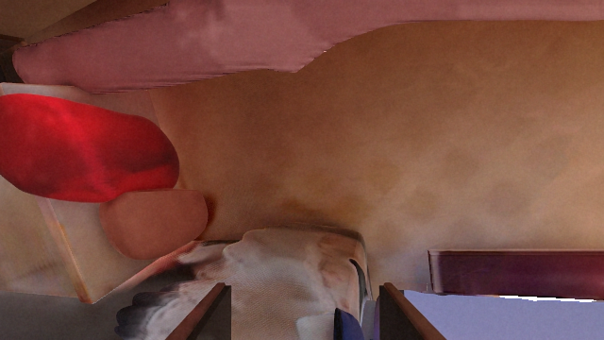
distance from the reddish-brown rounded block at (147, 220) to the spot at (180, 159) is roughly 7 inches
The reddish-brown rounded block at (147, 220) sits 14 inches from the camera.
The distance from the camera to the red pouch at (78, 155) comes out to 12 inches.
The spot at (9, 244) and the spot at (537, 103) differ in depth, and the closer of them is the spot at (537, 103).
Between the spot at (465, 42) and the spot at (180, 159), the greater distance from the camera belongs to the spot at (180, 159).
